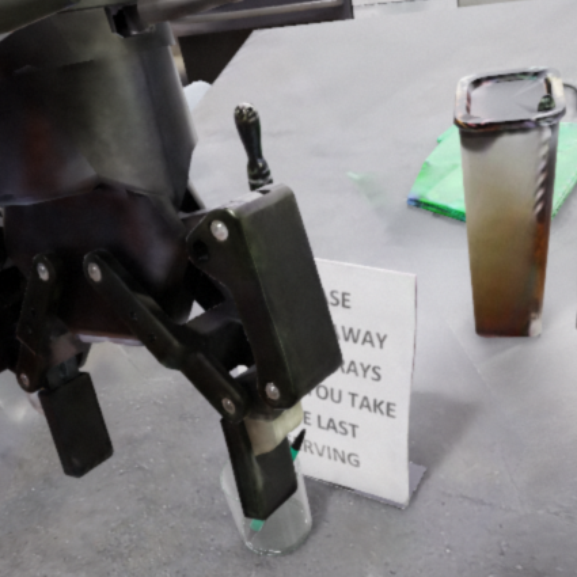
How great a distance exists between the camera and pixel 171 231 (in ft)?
0.760

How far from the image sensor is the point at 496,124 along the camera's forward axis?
0.834 metres

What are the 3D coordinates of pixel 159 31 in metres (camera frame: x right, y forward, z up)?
(-0.037, 0.234, 0.071)

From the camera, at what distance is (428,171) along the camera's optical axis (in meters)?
1.371

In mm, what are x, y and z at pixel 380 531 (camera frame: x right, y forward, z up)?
(94, 800, -250)

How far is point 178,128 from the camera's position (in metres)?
0.241

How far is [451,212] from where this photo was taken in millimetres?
1263

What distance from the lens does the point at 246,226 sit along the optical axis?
21.2cm

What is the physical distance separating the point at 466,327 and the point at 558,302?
4.95 inches

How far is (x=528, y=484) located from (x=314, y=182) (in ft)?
2.488

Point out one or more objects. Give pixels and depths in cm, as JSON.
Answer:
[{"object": "tall brown container", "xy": [511, 183], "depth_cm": 87.6}]

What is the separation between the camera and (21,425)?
1.036 m

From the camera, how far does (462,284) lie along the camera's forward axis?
1119mm
